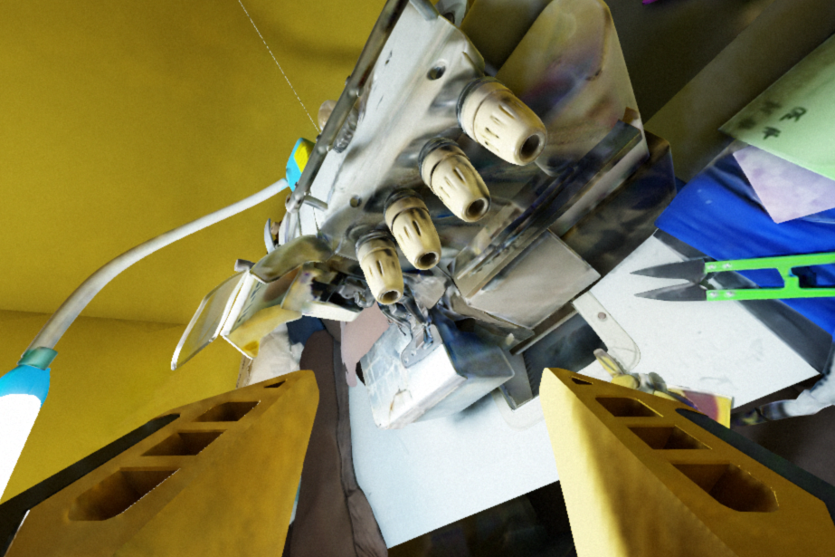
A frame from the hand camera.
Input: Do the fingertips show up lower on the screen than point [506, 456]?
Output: no
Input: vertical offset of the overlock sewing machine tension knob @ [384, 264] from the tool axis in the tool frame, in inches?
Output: 0.8 inches up
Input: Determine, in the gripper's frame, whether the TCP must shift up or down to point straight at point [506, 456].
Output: down
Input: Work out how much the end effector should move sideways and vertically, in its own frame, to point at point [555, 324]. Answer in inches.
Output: 5.5 inches right; 4.2 inches down
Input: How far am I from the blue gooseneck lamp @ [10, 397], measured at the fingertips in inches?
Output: 7.8 inches
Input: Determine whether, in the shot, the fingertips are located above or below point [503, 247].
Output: below
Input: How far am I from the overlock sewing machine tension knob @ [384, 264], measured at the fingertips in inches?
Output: 2.5 inches
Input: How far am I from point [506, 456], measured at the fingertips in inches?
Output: 8.4 inches
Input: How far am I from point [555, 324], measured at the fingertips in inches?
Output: 9.9 inches
